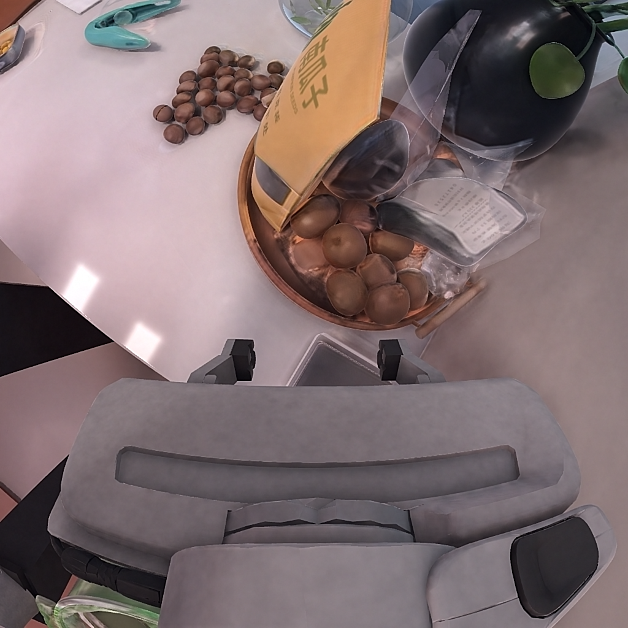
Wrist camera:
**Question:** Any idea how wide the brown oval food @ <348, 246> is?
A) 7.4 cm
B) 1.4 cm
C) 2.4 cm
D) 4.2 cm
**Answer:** D)

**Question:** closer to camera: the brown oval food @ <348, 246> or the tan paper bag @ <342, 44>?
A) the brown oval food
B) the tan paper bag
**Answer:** B)

